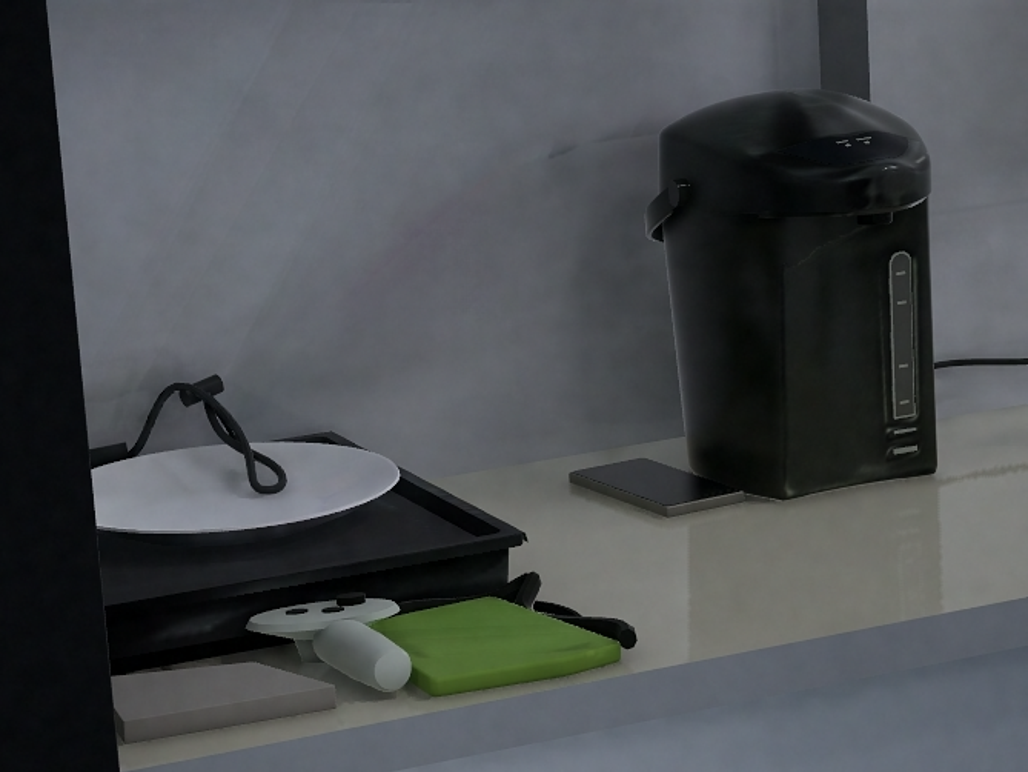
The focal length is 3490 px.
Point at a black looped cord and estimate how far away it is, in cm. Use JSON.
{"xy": [114, 452], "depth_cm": 283.5}
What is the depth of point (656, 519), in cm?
278.6
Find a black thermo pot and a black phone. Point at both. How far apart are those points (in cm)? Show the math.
Black thermo pot: pixel (781, 174), depth ≈ 271.9 cm
Black phone: pixel (661, 483), depth ≈ 285.4 cm
Gap across the image ≈ 25.2 cm
Depth gap = 285.4 − 271.9 = 13.5 cm
Straight-line distance = √(gap across the image² + depth gap²) = √(25.2² + 13.5²) = 28.6 cm
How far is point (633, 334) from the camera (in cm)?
301.3
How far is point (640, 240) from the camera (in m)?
2.997
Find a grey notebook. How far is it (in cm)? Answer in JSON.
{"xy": [255, 683], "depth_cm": 238.4}
